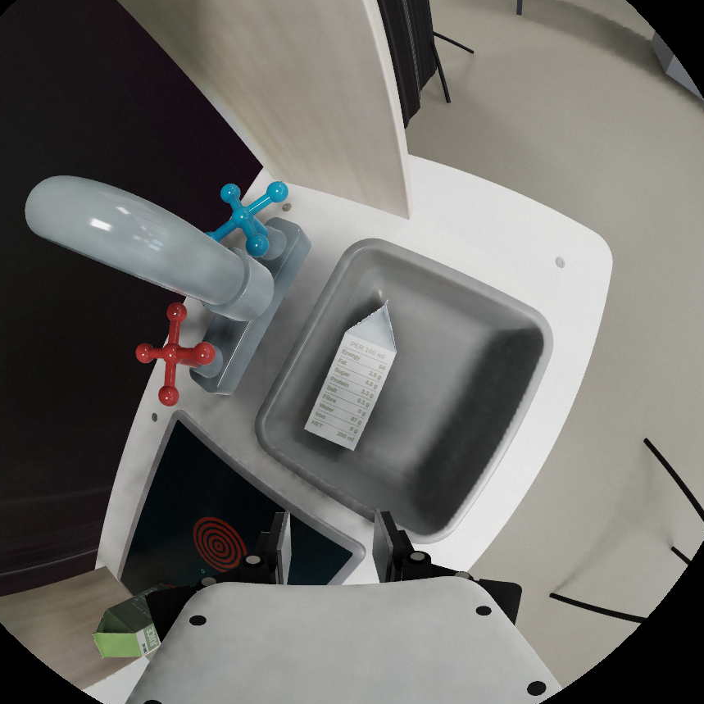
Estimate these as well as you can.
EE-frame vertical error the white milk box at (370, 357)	up 10.0 cm
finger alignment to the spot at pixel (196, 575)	left 11.4 cm and down 9.7 cm
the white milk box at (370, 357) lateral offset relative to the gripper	right 2.7 cm
